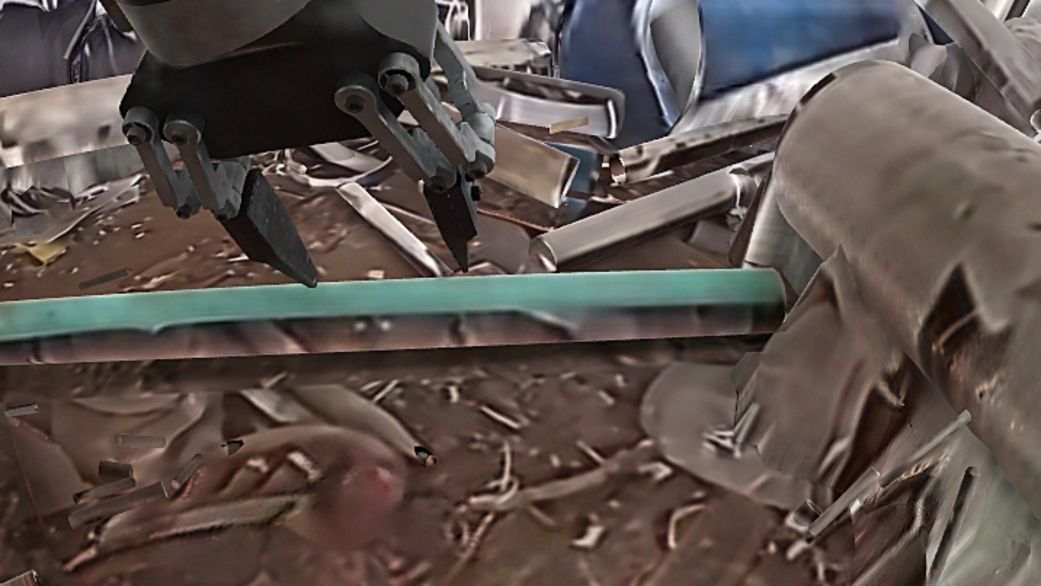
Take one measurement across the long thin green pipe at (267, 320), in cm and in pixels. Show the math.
True size ≈ 3.1 cm
Edges: (266, 285), (269, 354)
Apparent size = √((269 − 266)² + (354 − 285)²) = 69 px
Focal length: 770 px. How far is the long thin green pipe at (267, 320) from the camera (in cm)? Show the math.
Distance = focal length × true size ÷ apparent size = 770 × 3.1 ÷ 69 = 34.6 cm
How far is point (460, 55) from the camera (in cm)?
21.4
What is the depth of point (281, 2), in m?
0.157
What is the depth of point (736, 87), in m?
0.433
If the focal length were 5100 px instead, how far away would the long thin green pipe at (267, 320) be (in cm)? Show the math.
Distance = focal length × true size ÷ apparent size = 5100 × 3.1 ÷ 69 = 229.1 cm
